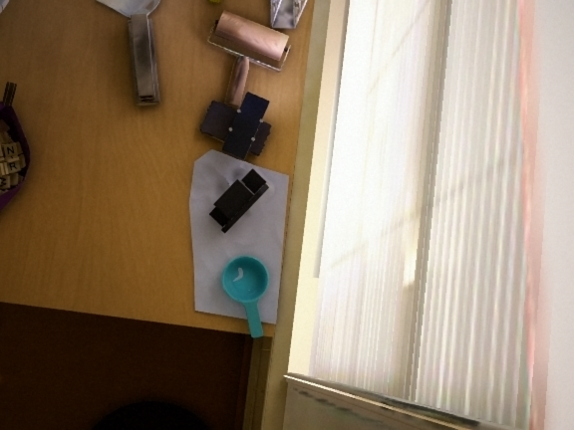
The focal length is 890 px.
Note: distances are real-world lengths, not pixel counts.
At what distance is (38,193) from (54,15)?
289 millimetres

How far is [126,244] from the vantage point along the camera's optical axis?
136.5 centimetres

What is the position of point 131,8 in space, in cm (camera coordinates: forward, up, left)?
(141.8, 33.3, 25.1)

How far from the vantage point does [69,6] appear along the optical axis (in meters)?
1.41

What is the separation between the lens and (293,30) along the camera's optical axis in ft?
4.75

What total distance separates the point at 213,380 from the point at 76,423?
0.33 meters

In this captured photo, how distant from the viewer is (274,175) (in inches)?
55.41

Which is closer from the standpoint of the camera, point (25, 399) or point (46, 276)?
point (46, 276)

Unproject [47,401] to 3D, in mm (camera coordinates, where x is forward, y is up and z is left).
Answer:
(2032, -432, 554)

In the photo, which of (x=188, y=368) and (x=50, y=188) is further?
(x=188, y=368)

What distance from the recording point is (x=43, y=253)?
1348 millimetres

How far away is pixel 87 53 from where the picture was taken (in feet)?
4.59

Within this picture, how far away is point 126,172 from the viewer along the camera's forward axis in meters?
1.38

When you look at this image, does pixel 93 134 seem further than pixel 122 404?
No

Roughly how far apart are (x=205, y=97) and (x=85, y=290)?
1.178 feet

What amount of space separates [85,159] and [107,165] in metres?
0.04

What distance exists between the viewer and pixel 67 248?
1.35 m
